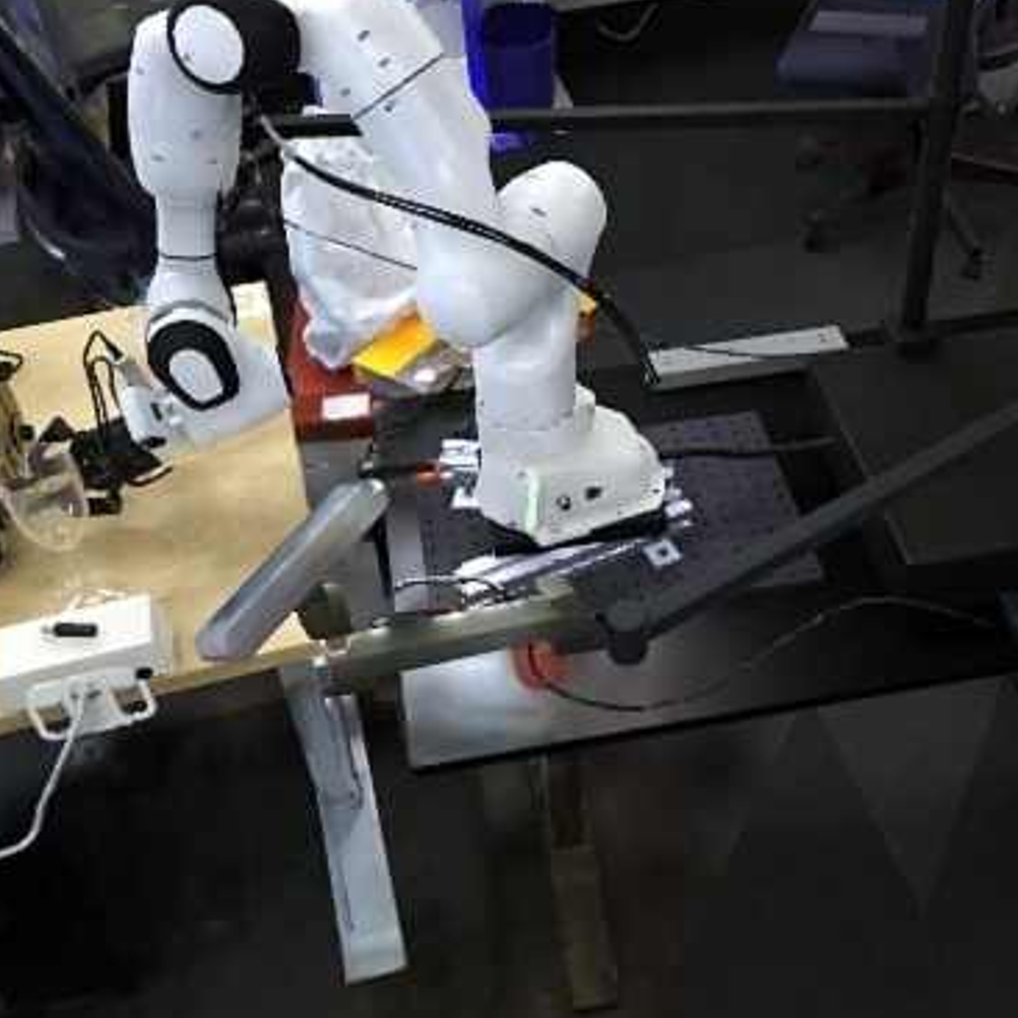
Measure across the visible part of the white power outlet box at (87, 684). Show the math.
Actual size ≈ 14.0 cm
Edges: (70, 612), (99, 734)
Size in the image = sqrt((99 - 70)^2 + (734 - 612)^2) = 125 px
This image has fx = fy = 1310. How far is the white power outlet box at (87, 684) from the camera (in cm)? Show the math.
Depth = focal length * actual size / size in the image = 1310 * 14.0 / 125 = 146.7 cm
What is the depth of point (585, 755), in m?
2.224
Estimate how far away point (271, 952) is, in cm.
198.9
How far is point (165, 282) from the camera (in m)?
1.507
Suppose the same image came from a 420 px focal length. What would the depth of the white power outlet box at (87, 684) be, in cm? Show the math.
Depth = focal length * actual size / size in the image = 420 * 14.0 / 125 = 47.0 cm
